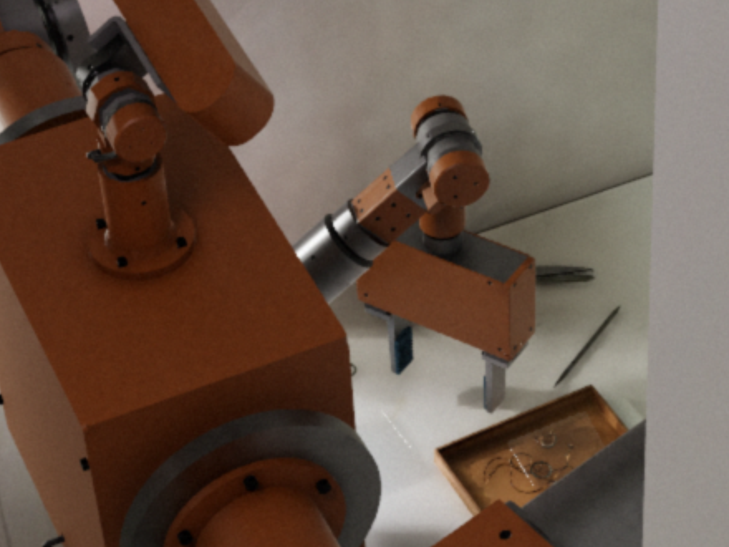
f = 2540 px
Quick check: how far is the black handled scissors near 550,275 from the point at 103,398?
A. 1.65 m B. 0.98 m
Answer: B
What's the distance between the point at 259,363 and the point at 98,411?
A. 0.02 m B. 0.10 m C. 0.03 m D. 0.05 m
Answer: B
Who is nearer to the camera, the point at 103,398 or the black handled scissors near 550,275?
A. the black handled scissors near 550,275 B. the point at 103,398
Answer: B
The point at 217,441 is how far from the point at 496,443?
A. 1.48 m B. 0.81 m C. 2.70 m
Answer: B
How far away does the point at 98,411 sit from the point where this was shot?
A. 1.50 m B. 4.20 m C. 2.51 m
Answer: A
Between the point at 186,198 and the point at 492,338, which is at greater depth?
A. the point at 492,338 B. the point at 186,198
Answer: A
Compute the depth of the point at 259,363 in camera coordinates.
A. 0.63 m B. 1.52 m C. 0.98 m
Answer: B
